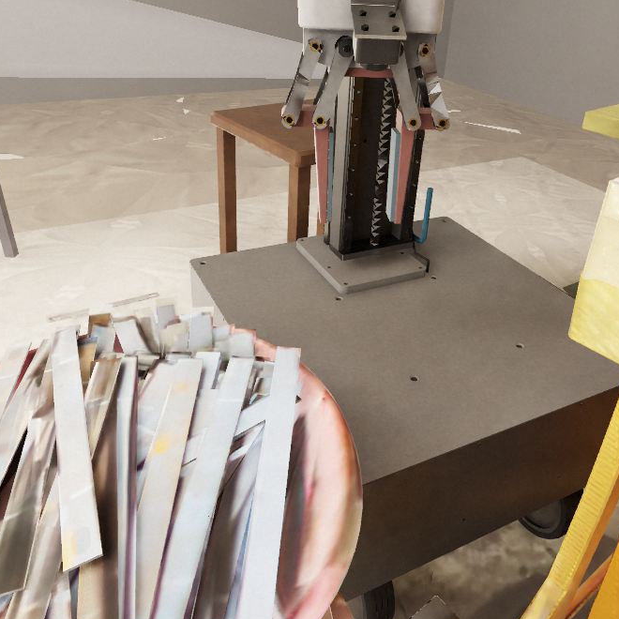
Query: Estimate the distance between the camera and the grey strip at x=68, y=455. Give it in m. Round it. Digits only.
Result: 0.45
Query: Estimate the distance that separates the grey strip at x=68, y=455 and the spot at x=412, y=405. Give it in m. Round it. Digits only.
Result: 0.44
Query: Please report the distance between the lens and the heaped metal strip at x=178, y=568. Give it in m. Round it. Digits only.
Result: 0.39
